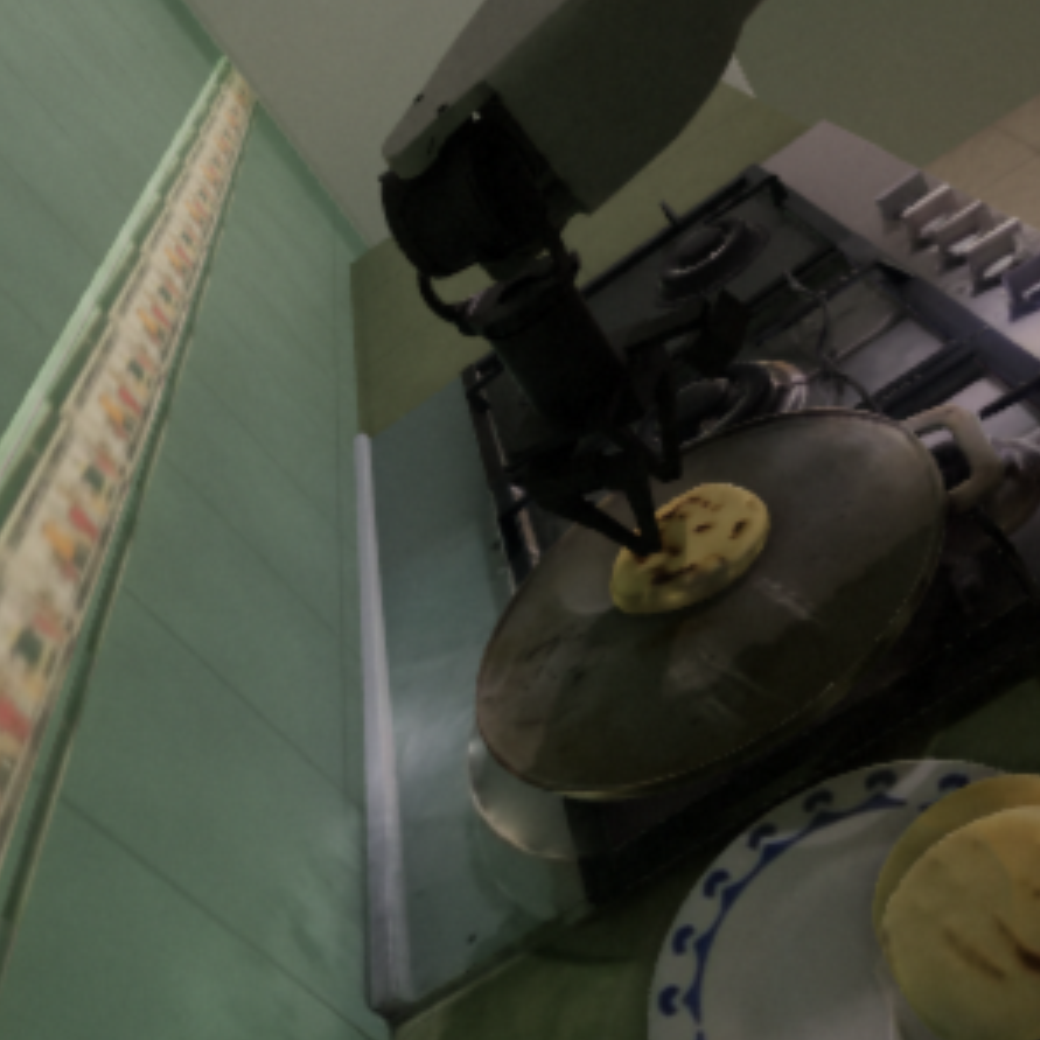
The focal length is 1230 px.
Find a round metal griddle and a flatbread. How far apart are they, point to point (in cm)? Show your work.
Round metal griddle: pixel (856, 555), depth ≈ 68.3 cm
Flatbread: pixel (716, 537), depth ≈ 74.3 cm
Difference across the image ≈ 7.3 cm
Depth difference = 74.3 - 68.3 = 6.0 cm
Straight-line distance = sqrt(difference across the image^2 + depth difference^2) = sqrt(7.3^2 + 6.0^2) = 9.4 cm
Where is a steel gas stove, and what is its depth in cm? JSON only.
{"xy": [439, 579], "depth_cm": 104.9}
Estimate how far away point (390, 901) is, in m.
0.76
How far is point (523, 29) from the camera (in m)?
0.59
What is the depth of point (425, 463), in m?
1.25
